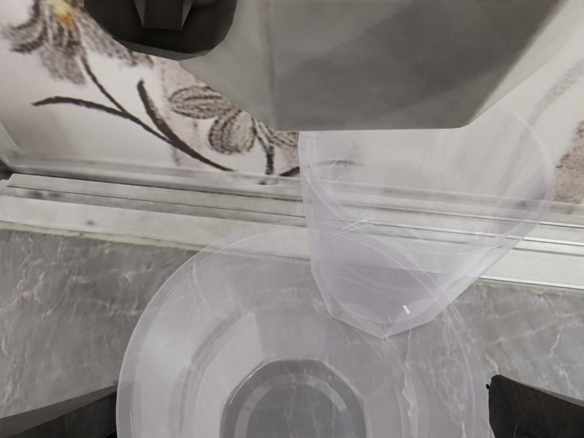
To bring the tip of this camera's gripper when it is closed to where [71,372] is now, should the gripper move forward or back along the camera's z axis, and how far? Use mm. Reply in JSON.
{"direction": "forward", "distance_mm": 70}

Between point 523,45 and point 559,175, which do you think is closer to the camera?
point 523,45

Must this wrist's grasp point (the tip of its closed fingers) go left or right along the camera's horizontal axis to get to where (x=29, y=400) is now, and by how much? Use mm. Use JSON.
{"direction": "left", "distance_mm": 116}

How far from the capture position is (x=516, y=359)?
19.1 cm

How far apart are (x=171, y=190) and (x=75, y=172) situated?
0.331 feet

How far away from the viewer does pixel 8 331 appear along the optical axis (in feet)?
0.64

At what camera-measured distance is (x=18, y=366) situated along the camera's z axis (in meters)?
0.19

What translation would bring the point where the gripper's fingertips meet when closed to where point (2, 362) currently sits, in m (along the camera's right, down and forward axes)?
(-0.133, 0.012, 0.072)

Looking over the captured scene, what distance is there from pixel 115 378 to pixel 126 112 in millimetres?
173

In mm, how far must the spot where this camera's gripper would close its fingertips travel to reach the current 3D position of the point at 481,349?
114

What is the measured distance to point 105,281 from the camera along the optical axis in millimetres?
211

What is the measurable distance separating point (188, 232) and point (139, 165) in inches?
3.83

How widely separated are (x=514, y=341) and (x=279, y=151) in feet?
0.59

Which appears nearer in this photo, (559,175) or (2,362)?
(2,362)

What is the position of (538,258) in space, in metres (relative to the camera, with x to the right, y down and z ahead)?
(0.143, 0.023, 0.244)

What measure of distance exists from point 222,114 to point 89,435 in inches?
8.55

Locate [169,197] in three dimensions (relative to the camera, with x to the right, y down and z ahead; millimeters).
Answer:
(-77, -13, 267)

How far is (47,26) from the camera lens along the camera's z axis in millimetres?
235

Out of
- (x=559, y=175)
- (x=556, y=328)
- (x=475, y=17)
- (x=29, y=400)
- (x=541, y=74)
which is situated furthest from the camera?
(x=559, y=175)

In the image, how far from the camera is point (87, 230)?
251 mm

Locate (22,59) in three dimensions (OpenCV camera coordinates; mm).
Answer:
(-163, -96, 254)

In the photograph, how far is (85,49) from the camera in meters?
0.24

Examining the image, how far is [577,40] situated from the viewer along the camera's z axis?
0.21 m

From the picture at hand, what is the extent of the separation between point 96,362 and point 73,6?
0.18 m

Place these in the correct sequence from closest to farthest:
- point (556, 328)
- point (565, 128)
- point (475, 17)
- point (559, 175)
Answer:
point (475, 17) → point (556, 328) → point (565, 128) → point (559, 175)

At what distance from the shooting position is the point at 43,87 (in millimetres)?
269

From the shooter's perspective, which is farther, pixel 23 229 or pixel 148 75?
pixel 148 75
